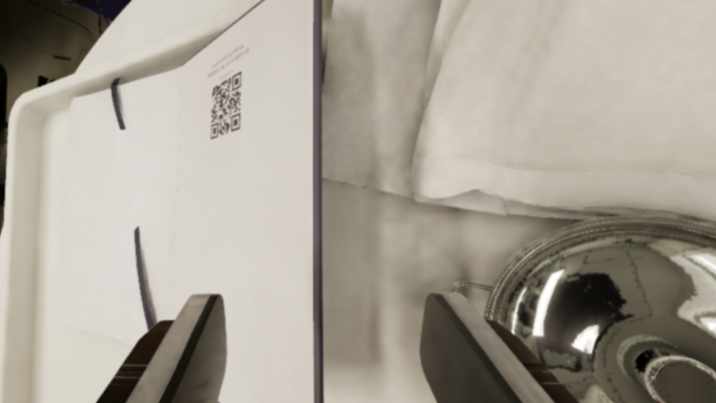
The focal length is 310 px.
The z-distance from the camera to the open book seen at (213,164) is 16.6 cm.
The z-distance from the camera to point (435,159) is 15.4 cm.
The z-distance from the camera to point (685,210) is 13.2 cm.
